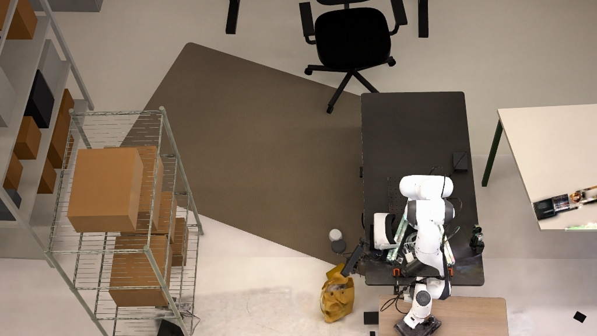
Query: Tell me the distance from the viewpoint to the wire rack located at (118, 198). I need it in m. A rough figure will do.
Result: ~3.6 m
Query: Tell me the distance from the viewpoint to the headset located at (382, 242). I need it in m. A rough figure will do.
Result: ~4.1 m
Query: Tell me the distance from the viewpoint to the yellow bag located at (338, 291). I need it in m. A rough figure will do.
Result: ~4.7 m
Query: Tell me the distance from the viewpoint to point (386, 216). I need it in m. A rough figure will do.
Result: ~4.2 m
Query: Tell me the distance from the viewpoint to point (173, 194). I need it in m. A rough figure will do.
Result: ~4.3 m
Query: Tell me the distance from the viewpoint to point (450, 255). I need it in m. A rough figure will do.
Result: ~4.2 m
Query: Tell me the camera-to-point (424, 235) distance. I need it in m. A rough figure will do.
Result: ~3.6 m
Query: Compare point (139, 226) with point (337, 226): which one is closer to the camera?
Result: point (139, 226)
